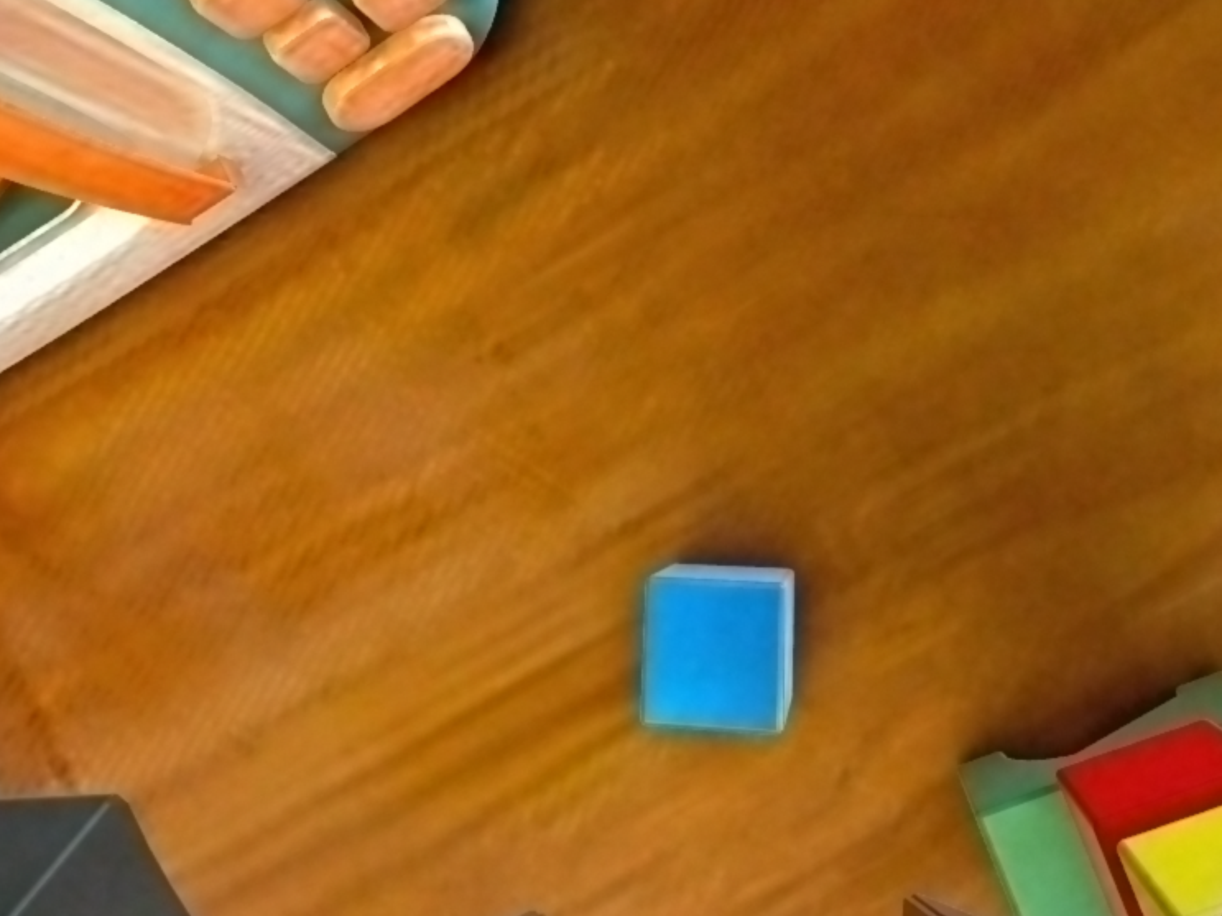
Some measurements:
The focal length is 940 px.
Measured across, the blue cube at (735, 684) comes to 32 mm.
